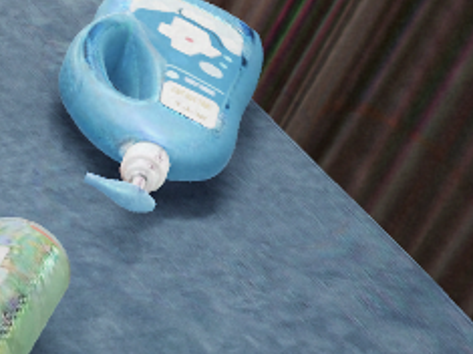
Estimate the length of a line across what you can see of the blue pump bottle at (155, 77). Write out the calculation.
True span ≈ 14.4 cm
Endpoints: (68, 46), (245, 110)
Apparent span = √((245 - 68)² + (110 - 46)²) = 188 px
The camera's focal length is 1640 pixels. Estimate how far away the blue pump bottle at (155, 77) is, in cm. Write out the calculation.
Depth = focal length · true span / apparent span = 1640 · 14.4 / 188 = 125.6 cm
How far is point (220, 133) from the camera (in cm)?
119.6
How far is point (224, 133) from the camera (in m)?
1.20
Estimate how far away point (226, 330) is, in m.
1.10
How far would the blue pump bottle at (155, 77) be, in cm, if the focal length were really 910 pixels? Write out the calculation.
Depth = focal length · true span / apparent span = 910 · 14.4 / 188 = 69.7 cm
